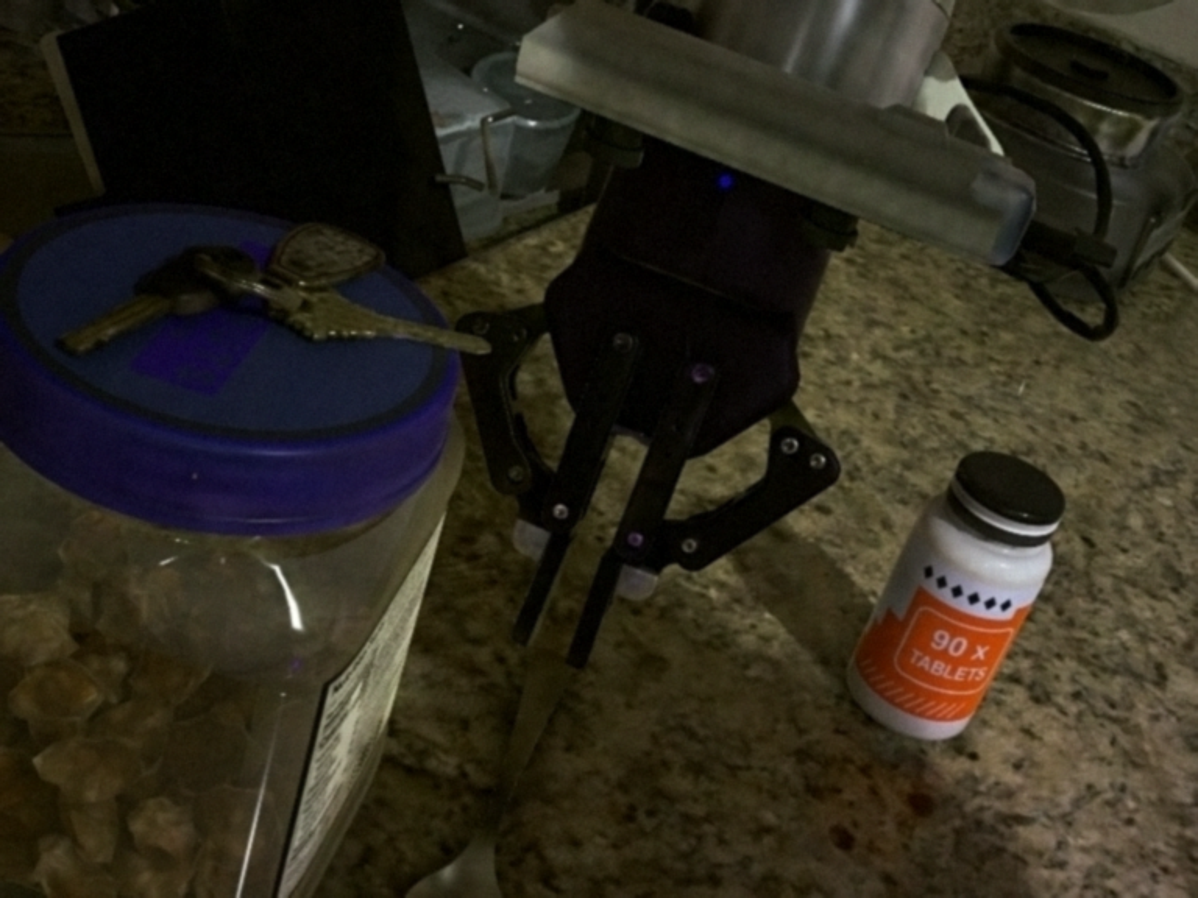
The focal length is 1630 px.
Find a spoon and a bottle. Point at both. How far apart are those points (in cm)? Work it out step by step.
Spoon: pixel (476, 869), depth ≈ 49.2 cm
Bottle: pixel (925, 661), depth ≈ 59.1 cm
Gap across the image ≈ 16.3 cm
Depth gap = 59.1 - 49.2 = 9.9 cm
Total distance = sqrt(gap across the image^2 + depth gap^2) = sqrt(16.3^2 + 9.9^2) = 19.1 cm
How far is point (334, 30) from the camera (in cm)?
84.3
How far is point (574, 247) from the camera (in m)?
0.883
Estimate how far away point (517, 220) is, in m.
1.151
